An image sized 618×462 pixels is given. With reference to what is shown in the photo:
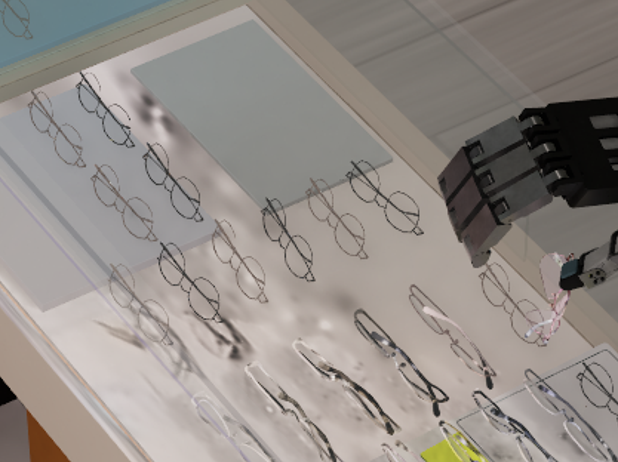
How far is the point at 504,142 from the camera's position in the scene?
348.1 cm

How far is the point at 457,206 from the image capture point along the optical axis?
3520 mm

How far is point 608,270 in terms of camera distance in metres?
3.543

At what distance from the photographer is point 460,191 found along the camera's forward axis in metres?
3.513

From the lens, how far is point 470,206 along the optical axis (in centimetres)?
350.1

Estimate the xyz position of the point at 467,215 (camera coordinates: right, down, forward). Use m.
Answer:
(0.154, -0.015, 3.506)

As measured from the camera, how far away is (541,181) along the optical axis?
136.01 inches

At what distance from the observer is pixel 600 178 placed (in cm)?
347.6

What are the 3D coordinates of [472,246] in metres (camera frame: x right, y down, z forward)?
(0.160, 0.015, 3.522)

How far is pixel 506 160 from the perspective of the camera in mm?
3476

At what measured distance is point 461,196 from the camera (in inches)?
138.26
